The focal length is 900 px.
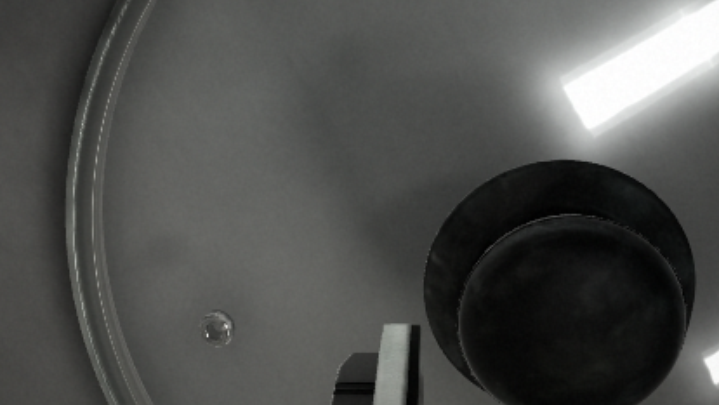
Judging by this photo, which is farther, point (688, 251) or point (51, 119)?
point (51, 119)

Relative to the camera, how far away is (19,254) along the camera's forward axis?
247mm

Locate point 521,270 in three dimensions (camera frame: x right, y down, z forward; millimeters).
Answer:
(32, 13, 178)

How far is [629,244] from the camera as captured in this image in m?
0.178

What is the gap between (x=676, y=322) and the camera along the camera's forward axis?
0.591 ft

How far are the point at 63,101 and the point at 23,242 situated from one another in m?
0.042

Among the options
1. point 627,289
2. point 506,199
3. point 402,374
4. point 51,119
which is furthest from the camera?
point 51,119

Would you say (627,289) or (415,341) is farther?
(627,289)

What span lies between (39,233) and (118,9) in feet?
0.231

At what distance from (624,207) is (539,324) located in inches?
1.40

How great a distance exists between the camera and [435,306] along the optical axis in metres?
0.206

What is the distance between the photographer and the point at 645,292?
177mm

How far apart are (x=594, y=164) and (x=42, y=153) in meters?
0.143

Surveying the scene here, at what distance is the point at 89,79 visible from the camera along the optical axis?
0.218 metres

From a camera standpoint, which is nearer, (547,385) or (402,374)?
(402,374)

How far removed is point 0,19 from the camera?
0.752 feet

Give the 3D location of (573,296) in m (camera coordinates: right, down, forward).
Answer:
(0.042, 0.018, 0.176)

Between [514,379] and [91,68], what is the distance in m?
0.124

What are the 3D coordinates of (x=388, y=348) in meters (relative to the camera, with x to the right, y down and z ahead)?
(0.005, 0.023, 0.143)

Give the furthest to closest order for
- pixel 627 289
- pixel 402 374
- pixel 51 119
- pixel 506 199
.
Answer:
1. pixel 51 119
2. pixel 506 199
3. pixel 627 289
4. pixel 402 374

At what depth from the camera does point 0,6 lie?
0.228 m

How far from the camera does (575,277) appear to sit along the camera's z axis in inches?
6.92

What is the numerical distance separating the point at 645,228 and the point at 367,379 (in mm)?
84
